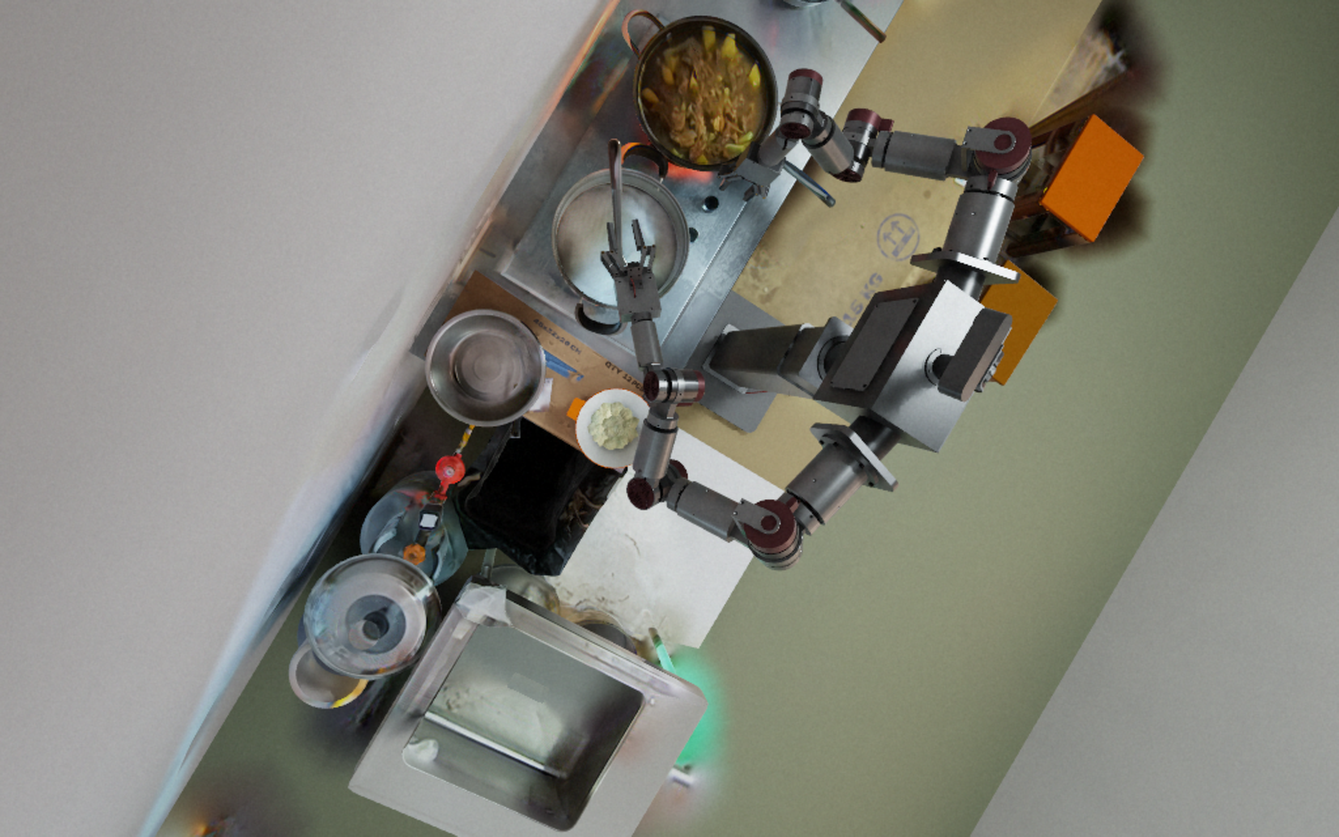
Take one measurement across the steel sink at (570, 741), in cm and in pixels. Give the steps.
Real size ≈ 74.4 cm
Edge pixels: (422, 655), (657, 792)
Size in pixels = √((657 - 422)² + (792 - 655)²) = 272 px
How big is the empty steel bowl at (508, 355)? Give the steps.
Real size ≈ 27.4 cm
Edge pixels: (425, 367), (546, 367)
Size in pixels = 546 - 425 = 121 px
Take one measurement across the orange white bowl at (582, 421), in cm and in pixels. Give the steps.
Real size ≈ 19.0 cm
Edge pixels: (592, 461), (615, 388)
Size in pixels = √((615 - 592)² + (461 - 388)²) = 77 px
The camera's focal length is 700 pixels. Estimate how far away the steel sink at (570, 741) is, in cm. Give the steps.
Depth = focal length · real size / size in pixels = 700 · 74.4 / 272 = 191.5 cm
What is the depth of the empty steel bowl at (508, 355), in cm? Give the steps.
Depth = focal length · real size / size in pixels = 700 · 27.4 / 121 = 158.5 cm
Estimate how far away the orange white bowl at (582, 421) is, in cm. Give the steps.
Depth = focal length · real size / size in pixels = 700 · 19.0 / 77 = 172.7 cm
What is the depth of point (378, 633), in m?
1.72
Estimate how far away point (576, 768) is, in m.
2.07
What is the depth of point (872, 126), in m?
1.48
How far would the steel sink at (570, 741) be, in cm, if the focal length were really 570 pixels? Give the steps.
Depth = focal length · real size / size in pixels = 570 · 74.4 / 272 = 155.9 cm
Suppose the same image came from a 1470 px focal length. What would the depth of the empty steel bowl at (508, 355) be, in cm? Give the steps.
Depth = focal length · real size / size in pixels = 1470 · 27.4 / 121 = 332.9 cm
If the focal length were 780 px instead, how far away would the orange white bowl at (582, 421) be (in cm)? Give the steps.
Depth = focal length · real size / size in pixels = 780 · 19.0 / 77 = 192.5 cm
